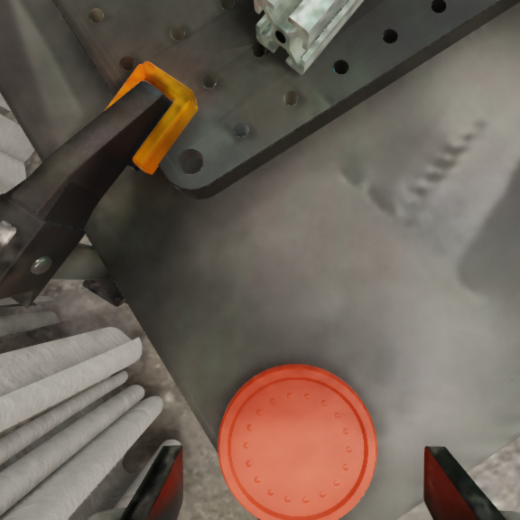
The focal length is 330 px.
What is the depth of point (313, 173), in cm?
15.6
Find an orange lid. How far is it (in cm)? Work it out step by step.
Pixel: (279, 430)
Opposite edges: (217, 441), (376, 441)
Size in pixels = 376 - 217 = 159 px
Actual size: about 6.8 cm
Depth = focal length * actual size / size in pixels = 330 * 6.8 / 159 = 14.1 cm
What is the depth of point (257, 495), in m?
0.142
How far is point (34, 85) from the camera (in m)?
0.158
